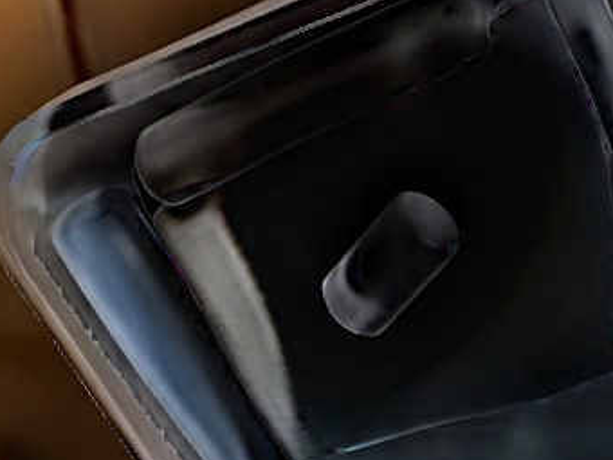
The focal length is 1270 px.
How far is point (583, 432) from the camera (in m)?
0.197
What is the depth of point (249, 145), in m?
0.198
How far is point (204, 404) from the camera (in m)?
0.232
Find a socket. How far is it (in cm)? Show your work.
Position in the image: (419, 257)
Opposite edges: (337, 320), (441, 207)
Apparent size = sqrt((441 - 337)**2 + (320 - 207)**2) = 154 px
Real size ~ 2.4 cm
Distance from the camera = focal length * real size / apparent size = 1270 * 2.4 / 154 = 19.8 cm
